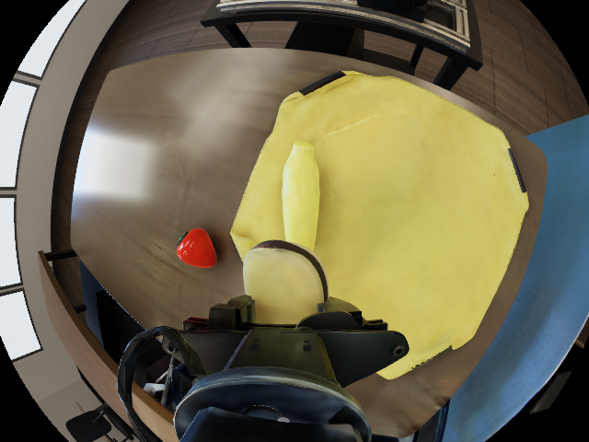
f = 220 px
distance from camera to the yellow toy banana at (299, 219): 7 inches
the point at (192, 106) minus the point at (425, 243) depth: 2 inches
camera range to the red toy strawberry at (190, 243): 8 inches
distance camera to the point at (488, 170): 6 inches
Euclidean distance the yellow toy banana at (299, 219) to the point at (488, 170): 8 inches
3D distance between the point at (425, 243) and the red toy strawberry at (190, 243): 9 inches
measured depth of the point at (164, 228): 10 inches
